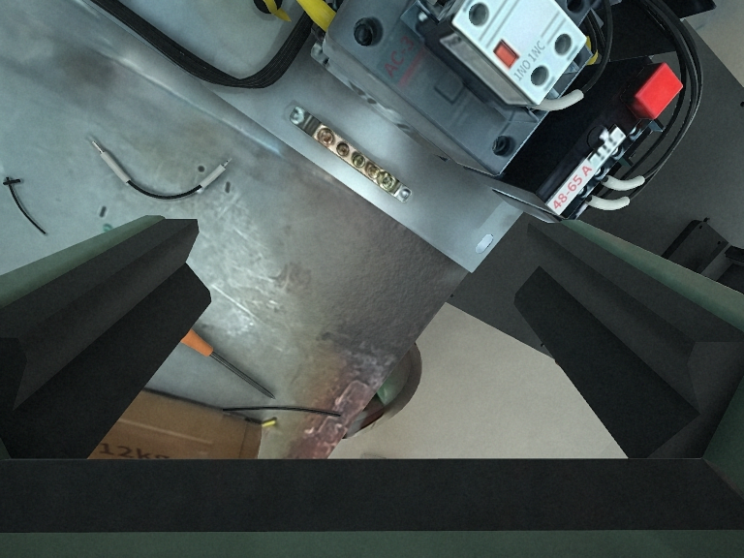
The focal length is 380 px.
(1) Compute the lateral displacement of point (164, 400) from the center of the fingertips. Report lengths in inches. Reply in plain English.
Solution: 6.7 in to the left.
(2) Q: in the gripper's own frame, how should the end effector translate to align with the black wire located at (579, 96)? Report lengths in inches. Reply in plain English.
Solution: 3.2 in to the right and 1.5 in up in the gripper frame.
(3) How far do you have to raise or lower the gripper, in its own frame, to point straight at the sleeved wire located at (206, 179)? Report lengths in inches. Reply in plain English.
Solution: In the gripper's own frame, the vertical correction needed to align with the sleeved wire located at (206, 179) is 0.4 in down.
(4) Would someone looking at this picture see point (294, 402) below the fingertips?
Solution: Yes.
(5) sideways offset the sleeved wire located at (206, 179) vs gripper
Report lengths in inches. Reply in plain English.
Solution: 4.3 in to the left to line up with the sleeved wire located at (206, 179).
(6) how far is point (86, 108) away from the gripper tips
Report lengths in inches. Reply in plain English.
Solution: That's about 9.5 in.
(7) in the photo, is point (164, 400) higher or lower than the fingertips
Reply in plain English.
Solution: In the photo, point (164, 400) appears lower than the fingertips.
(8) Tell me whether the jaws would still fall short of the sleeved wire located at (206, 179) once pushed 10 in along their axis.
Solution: No
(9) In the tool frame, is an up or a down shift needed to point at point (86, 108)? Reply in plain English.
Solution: In the tool frame, pointing straight at point (86, 108) requires the gripper to move up.
